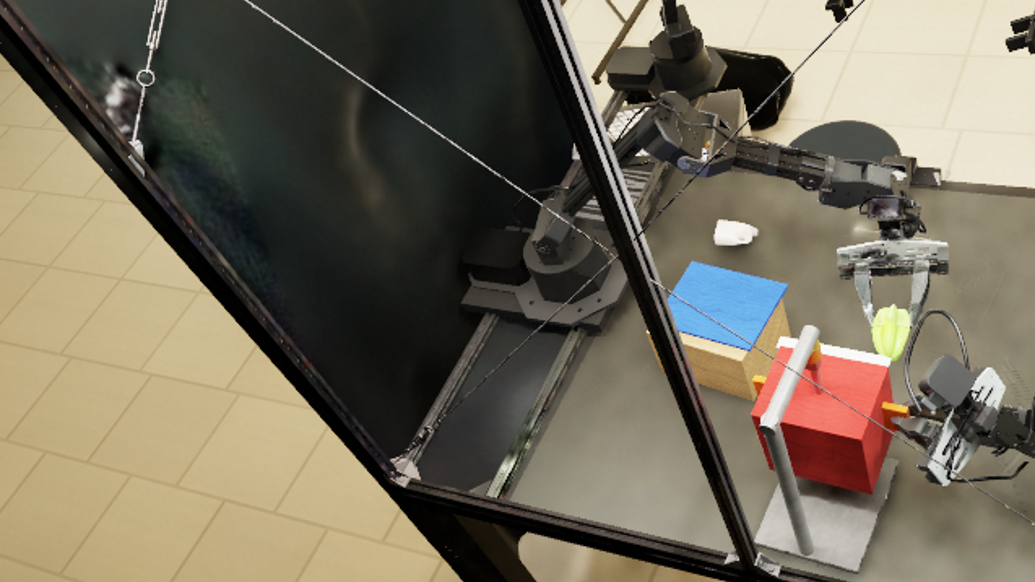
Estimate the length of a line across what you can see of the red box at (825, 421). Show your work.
Physical size ≈ 29.0 cm
Edge pixels: (788, 554), (846, 349)
Apparent size = √((846 − 788)² + (554 − 349)²) = 213 px
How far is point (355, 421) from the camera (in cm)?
152.3
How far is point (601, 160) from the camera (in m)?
0.834
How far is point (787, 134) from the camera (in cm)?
306.2
